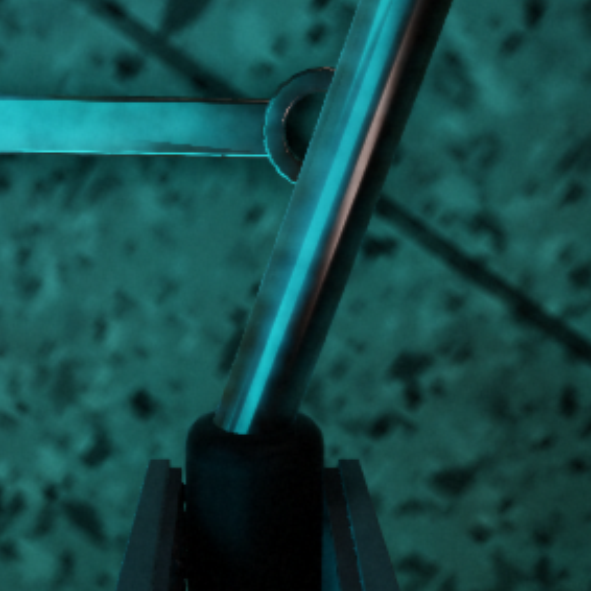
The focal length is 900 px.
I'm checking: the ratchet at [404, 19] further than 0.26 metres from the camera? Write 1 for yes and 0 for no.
0
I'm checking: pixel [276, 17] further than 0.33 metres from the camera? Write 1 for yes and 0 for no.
0
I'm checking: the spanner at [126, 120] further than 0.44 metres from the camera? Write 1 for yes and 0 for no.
0
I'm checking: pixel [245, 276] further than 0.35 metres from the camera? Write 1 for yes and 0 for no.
0
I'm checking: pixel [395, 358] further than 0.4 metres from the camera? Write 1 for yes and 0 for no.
0
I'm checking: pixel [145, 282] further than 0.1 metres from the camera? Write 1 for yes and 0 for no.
1
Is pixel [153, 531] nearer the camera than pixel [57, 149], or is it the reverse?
pixel [153, 531]
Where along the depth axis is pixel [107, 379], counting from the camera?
0.226 metres
